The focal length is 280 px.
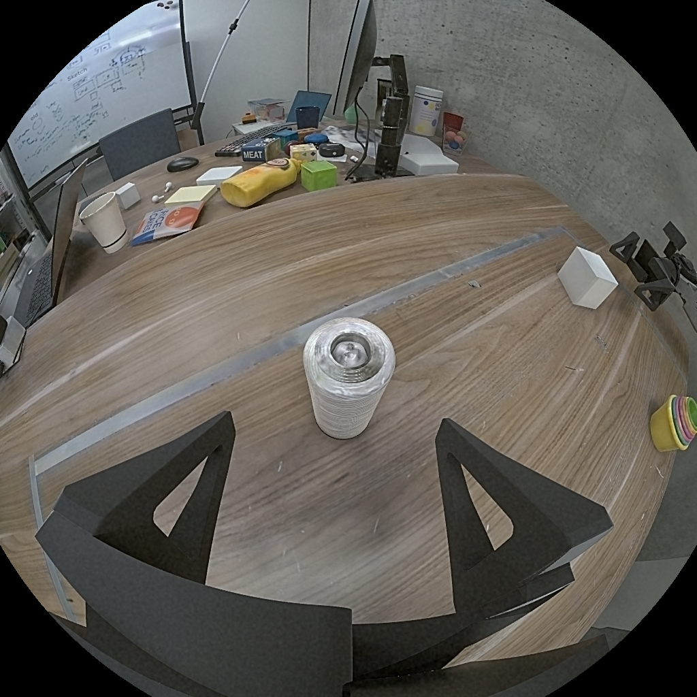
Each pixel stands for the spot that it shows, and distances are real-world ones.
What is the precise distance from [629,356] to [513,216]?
34.8 centimetres

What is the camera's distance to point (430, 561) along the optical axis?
164 mm

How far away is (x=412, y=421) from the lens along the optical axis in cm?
22.7

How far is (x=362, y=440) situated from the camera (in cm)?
21.6

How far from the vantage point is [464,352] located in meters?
0.266

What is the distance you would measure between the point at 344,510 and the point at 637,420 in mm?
416

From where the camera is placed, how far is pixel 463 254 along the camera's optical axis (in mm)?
351

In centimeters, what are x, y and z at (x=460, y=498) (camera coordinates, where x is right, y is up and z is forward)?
(4.3, -5.7, 8.8)

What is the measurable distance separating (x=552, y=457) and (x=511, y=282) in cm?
23.8

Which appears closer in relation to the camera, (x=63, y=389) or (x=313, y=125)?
(x=63, y=389)

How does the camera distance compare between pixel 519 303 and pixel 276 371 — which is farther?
pixel 519 303

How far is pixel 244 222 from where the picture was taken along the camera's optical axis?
14.37 inches

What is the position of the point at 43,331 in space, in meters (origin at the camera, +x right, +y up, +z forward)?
(-0.490, 0.027, 0.244)

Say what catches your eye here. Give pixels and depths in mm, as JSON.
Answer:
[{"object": "yellow mustard bottle", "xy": [256, 188], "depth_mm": 422}, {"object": "white paper cup", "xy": [100, 222], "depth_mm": 322}, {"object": "white tub", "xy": [423, 118], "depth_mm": 766}, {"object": "white string spool", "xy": [359, 371], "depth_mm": 133}, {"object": "monitor", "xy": [353, 55], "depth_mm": 385}]

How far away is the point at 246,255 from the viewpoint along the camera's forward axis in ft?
1.063

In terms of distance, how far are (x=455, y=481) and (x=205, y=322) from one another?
10.78 inches

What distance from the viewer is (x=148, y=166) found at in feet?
2.155

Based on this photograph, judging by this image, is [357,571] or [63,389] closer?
[357,571]
